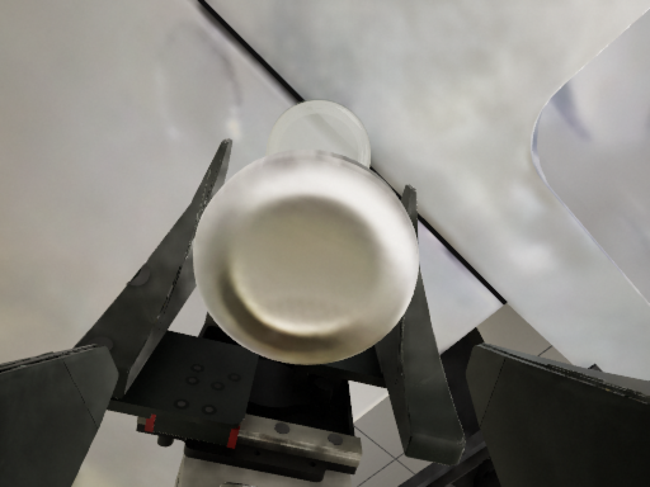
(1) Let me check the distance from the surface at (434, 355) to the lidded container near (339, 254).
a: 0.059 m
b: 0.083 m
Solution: b: 0.083 m
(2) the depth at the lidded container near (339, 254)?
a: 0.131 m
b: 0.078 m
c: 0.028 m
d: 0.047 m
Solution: a: 0.131 m
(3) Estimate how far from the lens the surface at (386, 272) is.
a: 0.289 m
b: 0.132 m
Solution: b: 0.132 m
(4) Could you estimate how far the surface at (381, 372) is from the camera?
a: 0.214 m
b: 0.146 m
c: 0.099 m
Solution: a: 0.214 m
